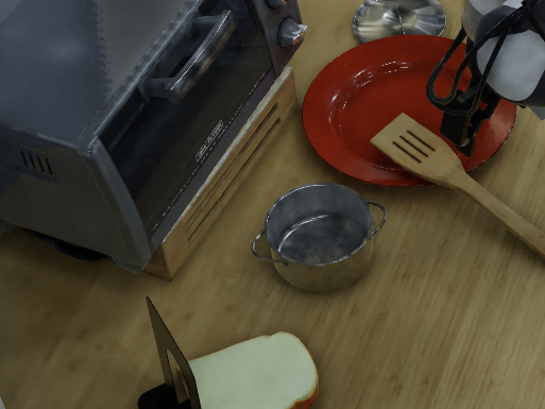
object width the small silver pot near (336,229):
0.4 feet
